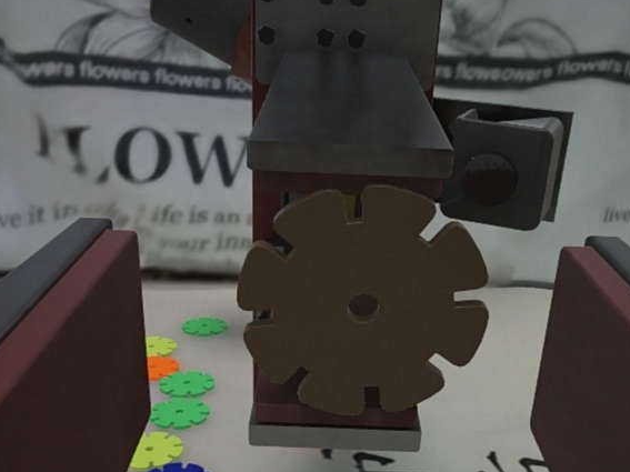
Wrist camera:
1. Which horizontal and vertical shift centers the end effector on the spot at (291,1) in inches? Use signs: + is left and down.
(0.4, -1.3)
2. sideways move needed to align with the brown snowflake block at (415,323) in inches? Count left as positive.
-0.4
